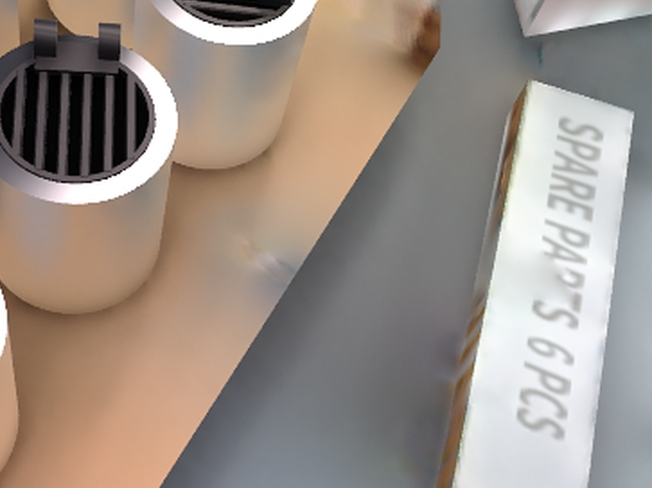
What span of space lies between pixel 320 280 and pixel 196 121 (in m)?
0.145

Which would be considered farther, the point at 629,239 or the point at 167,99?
the point at 629,239

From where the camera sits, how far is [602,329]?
62.6 cm

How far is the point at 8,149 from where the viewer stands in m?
0.449

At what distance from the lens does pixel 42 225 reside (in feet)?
1.517

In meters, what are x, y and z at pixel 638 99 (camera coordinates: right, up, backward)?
(0.214, 0.099, -0.765)

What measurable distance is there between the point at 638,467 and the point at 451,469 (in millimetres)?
125

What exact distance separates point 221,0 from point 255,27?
2.2 cm

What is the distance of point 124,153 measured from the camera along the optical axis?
0.463m

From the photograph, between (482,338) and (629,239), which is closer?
(482,338)

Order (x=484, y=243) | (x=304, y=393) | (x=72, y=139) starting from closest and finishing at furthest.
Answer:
(x=72, y=139), (x=304, y=393), (x=484, y=243)

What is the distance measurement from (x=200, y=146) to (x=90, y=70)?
107mm

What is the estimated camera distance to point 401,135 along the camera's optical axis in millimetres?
713

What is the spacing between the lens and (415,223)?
26.94 inches

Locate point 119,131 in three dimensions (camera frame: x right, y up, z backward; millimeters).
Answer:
(-86, 47, -467)

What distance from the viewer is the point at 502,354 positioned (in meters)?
0.607

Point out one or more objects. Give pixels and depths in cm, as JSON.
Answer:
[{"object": "long white box", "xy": [543, 431], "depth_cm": 59.1}]

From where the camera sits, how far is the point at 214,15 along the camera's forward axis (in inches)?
19.83
